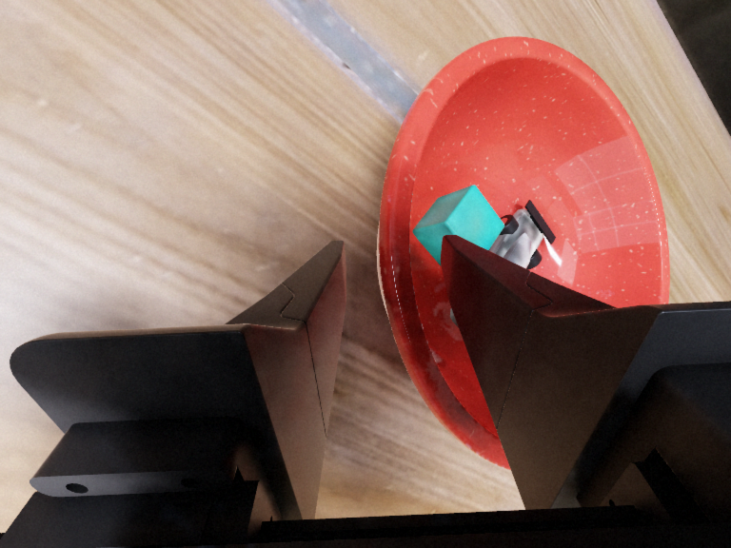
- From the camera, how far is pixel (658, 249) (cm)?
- 16.9 cm
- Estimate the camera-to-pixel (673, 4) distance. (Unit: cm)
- 30.3 cm
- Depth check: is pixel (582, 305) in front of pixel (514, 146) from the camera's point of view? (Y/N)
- Y
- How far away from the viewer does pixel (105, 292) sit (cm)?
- 10.9 cm
